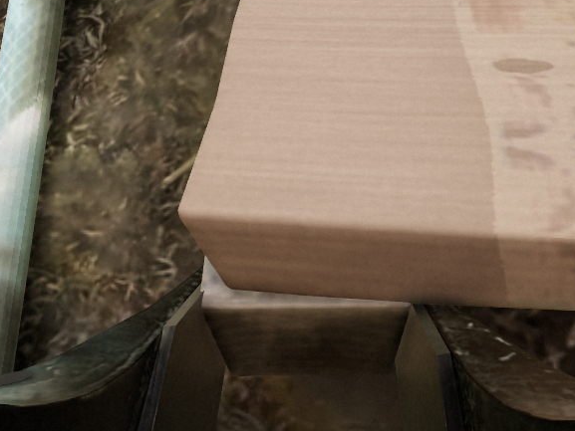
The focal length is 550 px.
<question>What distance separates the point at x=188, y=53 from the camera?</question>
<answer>The depth is 0.260 m.</answer>
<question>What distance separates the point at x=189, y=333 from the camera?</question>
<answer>The depth is 0.104 m.</answer>
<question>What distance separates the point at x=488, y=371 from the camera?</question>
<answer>The depth is 0.077 m.</answer>
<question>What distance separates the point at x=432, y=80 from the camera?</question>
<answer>The depth is 0.125 m.</answer>
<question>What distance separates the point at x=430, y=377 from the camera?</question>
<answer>The depth is 0.093 m.</answer>
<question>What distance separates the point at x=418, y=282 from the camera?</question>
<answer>The depth is 0.104 m.</answer>
